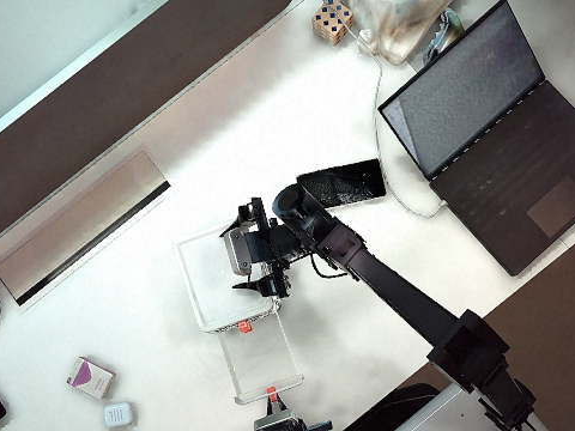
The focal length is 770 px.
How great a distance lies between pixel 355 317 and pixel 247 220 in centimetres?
32.0

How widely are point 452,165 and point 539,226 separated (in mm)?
197

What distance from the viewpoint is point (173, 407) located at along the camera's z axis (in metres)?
1.460

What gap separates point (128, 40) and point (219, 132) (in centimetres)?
34.4

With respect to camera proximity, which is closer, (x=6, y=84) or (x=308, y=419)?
(x=308, y=419)

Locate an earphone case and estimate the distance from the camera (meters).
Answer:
(113, 419), 1.444 meters

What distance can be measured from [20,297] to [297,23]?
766mm

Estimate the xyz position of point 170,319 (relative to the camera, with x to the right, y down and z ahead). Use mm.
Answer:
(-223, 198, 1484)

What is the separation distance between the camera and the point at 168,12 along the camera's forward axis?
1235 millimetres

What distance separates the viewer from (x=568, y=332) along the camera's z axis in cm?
214.2

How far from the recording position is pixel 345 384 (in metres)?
1.441

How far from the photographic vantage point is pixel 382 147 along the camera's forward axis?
1498 millimetres

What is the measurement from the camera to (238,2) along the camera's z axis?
1373mm

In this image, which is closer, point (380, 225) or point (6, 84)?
point (380, 225)

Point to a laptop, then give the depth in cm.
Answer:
[544,180], 144.7 cm

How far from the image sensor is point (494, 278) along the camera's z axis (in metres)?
1.447

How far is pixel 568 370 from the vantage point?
6.982 ft

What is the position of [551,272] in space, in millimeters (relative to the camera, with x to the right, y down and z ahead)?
(741, 160, 2168)

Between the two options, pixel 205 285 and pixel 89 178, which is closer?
pixel 205 285

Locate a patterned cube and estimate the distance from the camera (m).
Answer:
(334, 30), 1.476 m
